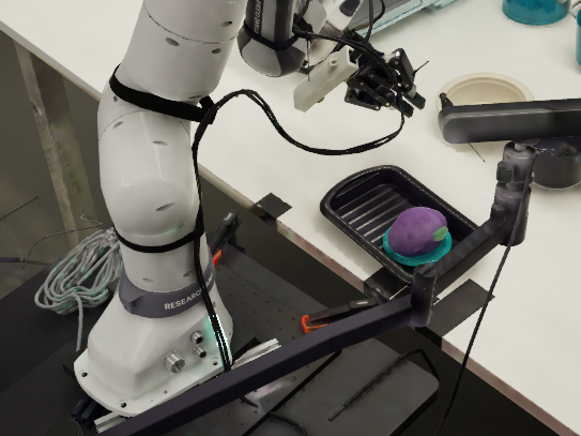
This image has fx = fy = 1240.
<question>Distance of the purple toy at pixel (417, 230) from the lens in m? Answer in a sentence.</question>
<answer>The estimated depth of the purple toy at pixel (417, 230) from the camera is 1.76m.</answer>
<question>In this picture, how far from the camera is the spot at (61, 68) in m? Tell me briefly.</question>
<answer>The spot at (61, 68) is at a depth of 2.22m.</answer>
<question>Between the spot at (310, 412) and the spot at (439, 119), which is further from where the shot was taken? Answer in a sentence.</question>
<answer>Of the spot at (439, 119) and the spot at (310, 412), the more remote from the camera is the spot at (310, 412).</answer>
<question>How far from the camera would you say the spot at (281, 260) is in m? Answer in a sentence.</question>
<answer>In camera coordinates, the spot at (281, 260) has a depth of 2.90m.</answer>
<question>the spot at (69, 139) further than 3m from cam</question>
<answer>No</answer>
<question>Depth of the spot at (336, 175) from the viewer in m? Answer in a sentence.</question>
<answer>The distance between the lens and the spot at (336, 175) is 1.94m.</answer>
